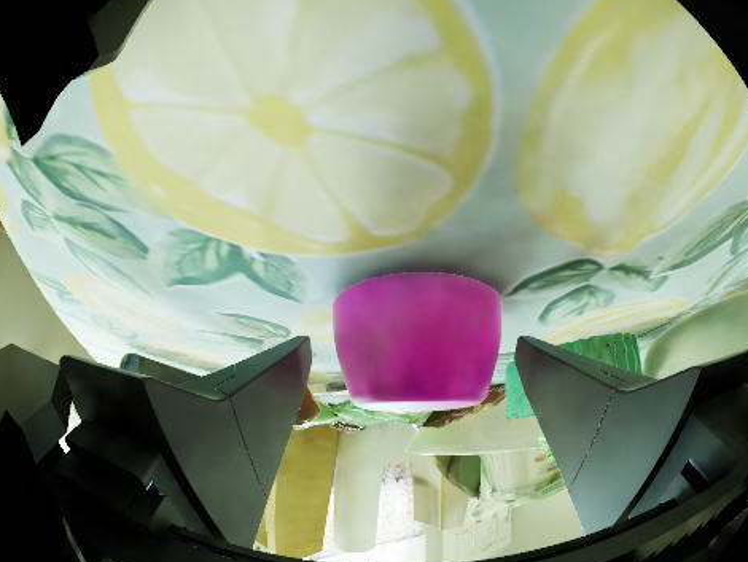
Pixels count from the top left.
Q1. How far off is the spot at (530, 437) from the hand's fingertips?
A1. 27.7 centimeters

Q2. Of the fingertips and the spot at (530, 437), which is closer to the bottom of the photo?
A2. The spot at (530, 437)

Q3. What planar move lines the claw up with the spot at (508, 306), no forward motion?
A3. Right by 3.5 centimeters, up by 1.4 centimeters

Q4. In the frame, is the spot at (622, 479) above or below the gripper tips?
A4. Below

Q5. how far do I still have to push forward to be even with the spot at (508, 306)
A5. 0.7 centimeters

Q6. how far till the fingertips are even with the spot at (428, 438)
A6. 20.6 centimeters

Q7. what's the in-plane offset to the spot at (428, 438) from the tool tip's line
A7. Right by 3.4 centimeters, down by 24.6 centimeters

